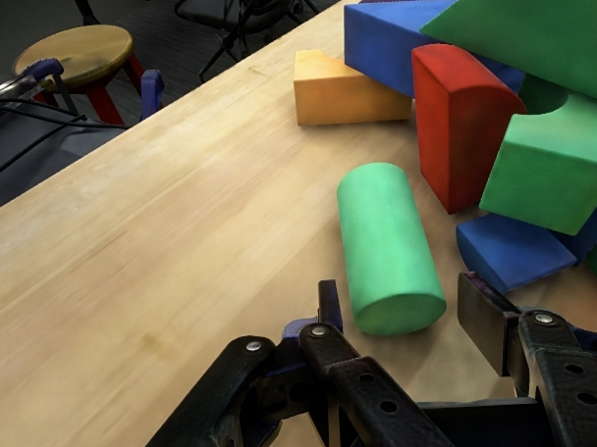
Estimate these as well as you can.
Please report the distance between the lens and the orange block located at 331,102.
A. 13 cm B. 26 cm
B
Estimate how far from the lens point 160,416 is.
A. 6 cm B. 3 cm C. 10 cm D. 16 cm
D
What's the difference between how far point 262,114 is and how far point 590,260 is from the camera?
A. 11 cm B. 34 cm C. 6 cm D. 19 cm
A
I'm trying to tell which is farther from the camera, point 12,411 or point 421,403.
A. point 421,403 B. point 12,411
B
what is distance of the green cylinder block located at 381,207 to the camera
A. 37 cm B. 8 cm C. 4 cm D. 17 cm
D
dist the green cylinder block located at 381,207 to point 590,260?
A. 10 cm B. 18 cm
A
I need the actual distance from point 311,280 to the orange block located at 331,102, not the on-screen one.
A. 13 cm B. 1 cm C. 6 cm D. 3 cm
A
